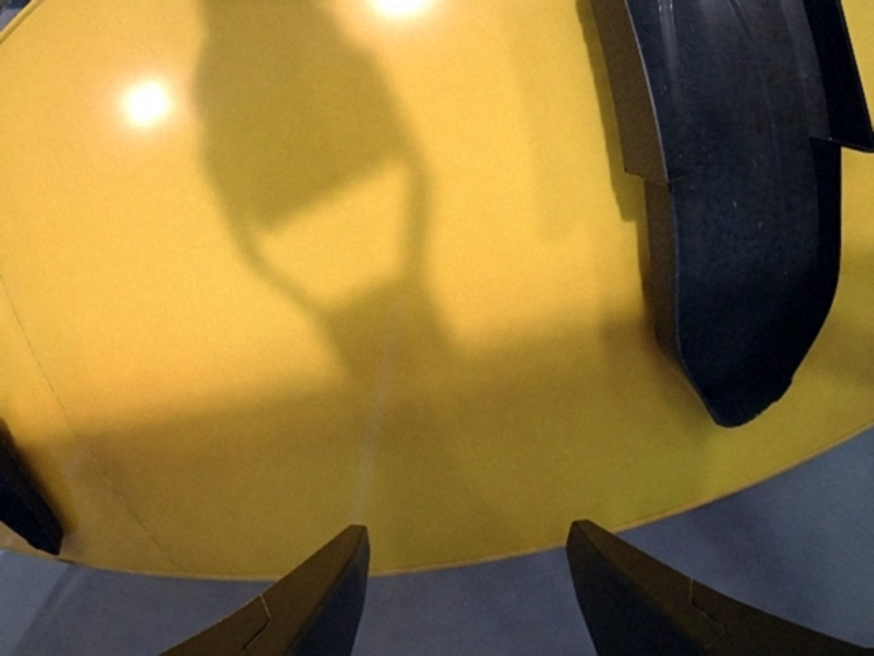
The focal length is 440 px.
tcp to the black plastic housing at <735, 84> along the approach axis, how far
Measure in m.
0.120 meters

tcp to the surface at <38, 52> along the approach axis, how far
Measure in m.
0.128 meters

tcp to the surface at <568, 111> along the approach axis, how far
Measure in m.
0.131 meters

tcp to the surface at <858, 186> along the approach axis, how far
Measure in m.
0.129 meters

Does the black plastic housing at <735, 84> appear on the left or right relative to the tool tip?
right

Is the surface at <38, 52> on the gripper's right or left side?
left

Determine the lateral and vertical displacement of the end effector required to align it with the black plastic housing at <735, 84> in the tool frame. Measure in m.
right: 0.144 meters, up: 0.143 meters

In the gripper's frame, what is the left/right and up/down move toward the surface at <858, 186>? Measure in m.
right: 0.268 meters, up: 0.106 meters

